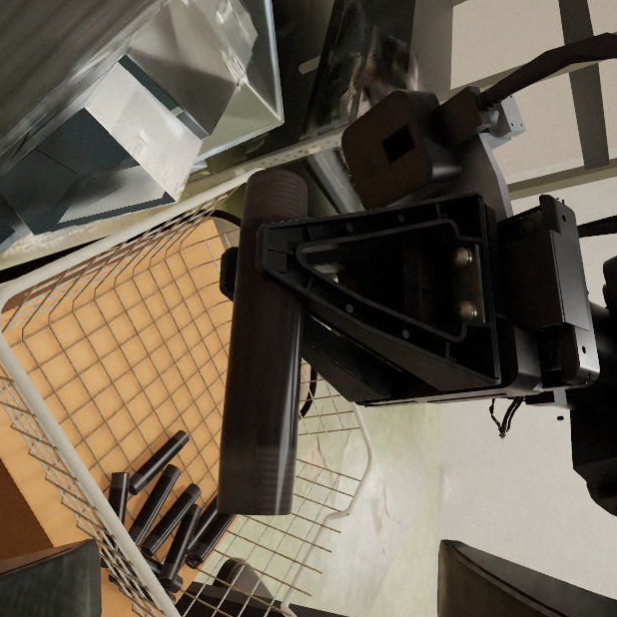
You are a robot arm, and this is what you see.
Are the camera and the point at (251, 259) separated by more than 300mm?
No.
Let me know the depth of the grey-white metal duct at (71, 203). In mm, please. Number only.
854
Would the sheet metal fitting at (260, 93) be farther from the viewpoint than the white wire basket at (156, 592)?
Yes.
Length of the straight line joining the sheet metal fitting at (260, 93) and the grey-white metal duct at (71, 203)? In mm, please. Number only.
400
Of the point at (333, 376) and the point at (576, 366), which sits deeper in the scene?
point at (333, 376)
